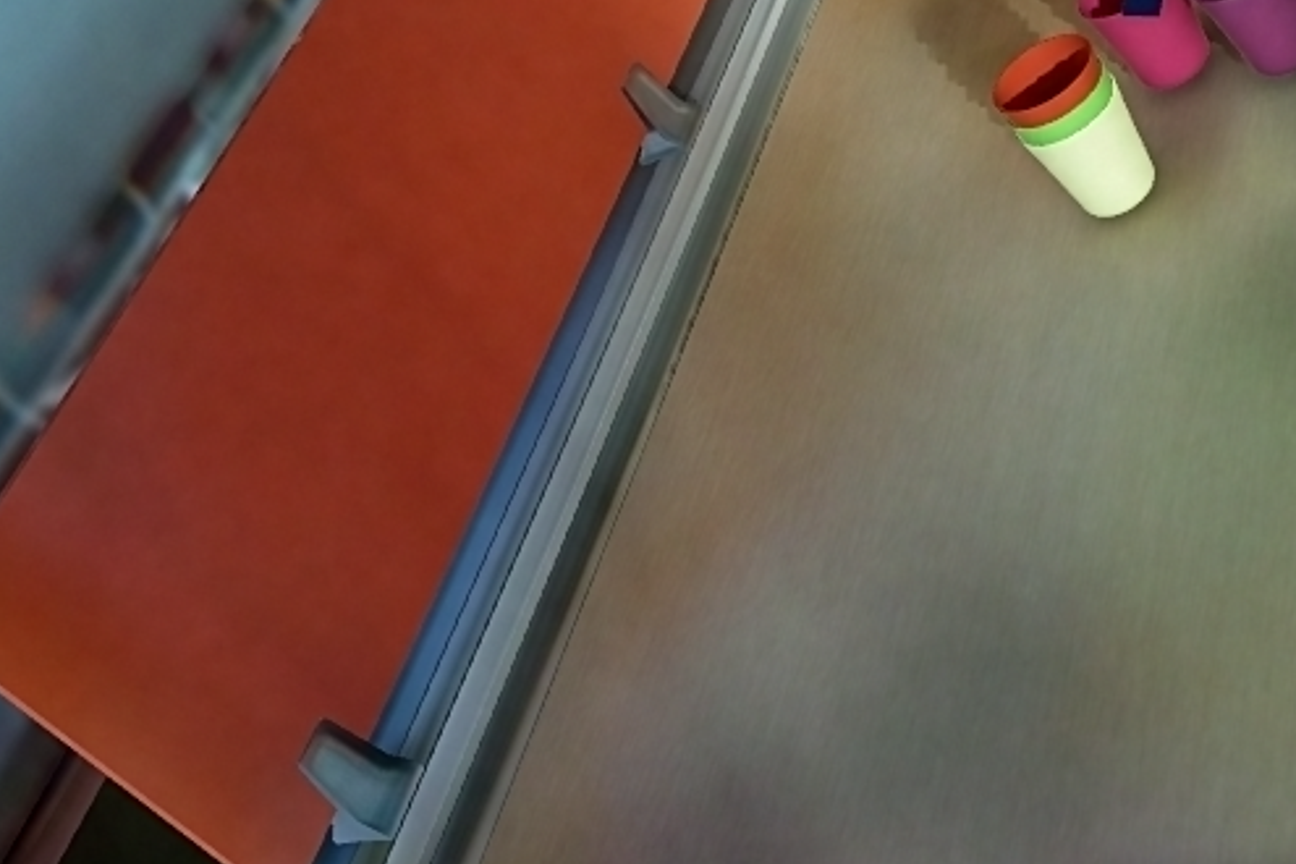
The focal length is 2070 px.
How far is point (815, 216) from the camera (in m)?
1.70
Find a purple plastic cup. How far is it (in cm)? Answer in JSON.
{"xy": [1258, 17], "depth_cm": 141.2}
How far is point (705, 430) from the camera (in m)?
1.57
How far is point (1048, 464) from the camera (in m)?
1.31
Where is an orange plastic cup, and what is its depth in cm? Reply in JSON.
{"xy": [1025, 82], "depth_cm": 144.7}
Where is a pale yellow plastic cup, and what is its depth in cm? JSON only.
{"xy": [1121, 179], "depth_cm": 142.9}
